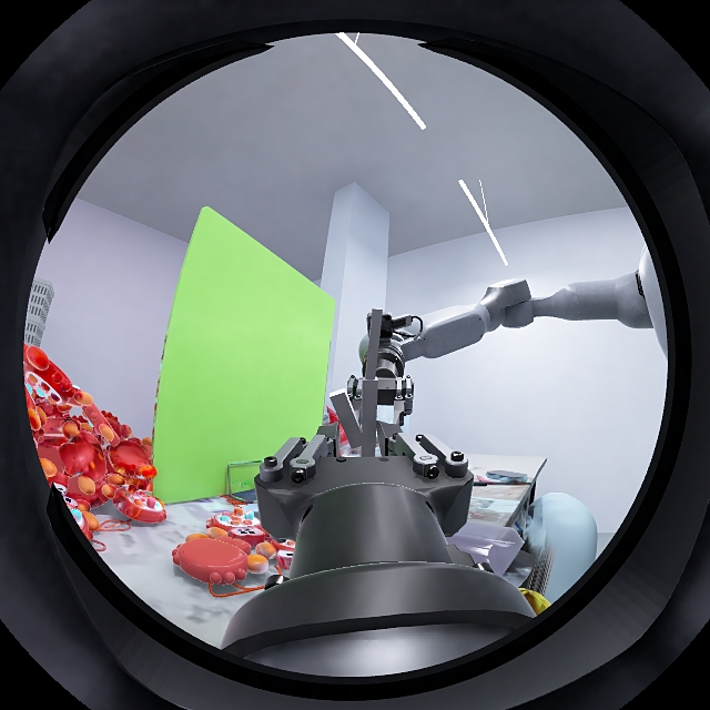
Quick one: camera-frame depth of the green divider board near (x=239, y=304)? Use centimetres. 64.7 centimetres, roughly.
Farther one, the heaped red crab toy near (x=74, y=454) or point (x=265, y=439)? I think point (x=265, y=439).
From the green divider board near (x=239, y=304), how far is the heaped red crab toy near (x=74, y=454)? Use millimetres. 462 millimetres
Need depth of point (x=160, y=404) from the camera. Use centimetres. I'd estimate 45.6 centimetres.
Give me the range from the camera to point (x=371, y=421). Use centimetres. I'd say 22.5 centimetres.
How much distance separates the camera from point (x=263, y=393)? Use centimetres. Depth: 72.4 centimetres.
